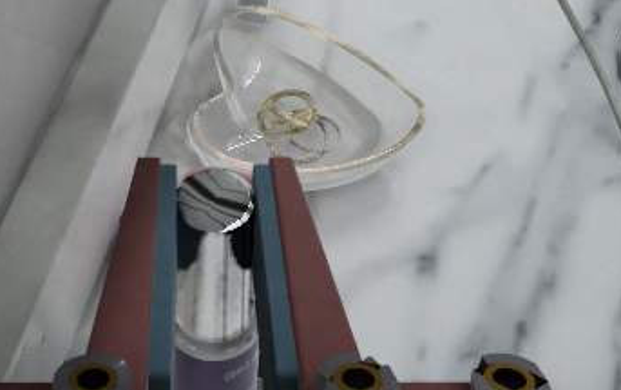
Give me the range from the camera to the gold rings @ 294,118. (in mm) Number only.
375
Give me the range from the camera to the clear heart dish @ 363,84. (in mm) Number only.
392
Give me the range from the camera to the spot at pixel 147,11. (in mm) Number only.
350
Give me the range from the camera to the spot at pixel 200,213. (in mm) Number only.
176
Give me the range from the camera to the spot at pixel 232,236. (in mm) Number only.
176
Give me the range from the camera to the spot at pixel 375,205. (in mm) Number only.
377
